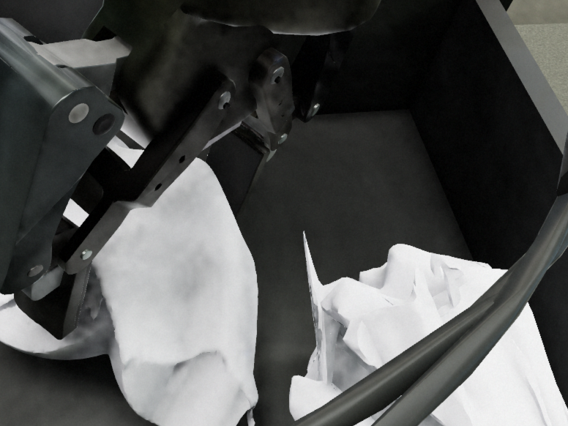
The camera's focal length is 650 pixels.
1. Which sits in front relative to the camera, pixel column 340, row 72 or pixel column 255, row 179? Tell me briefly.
Pixel column 255, row 179 is nearer.
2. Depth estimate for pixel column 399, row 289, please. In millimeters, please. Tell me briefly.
Estimated at 228 mm.
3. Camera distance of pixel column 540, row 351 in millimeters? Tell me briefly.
211 mm from the camera.
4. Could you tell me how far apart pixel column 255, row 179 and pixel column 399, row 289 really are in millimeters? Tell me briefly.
Looks like 71 mm.
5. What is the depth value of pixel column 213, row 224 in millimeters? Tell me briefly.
It's about 232 mm away.
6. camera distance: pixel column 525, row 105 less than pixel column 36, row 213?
no
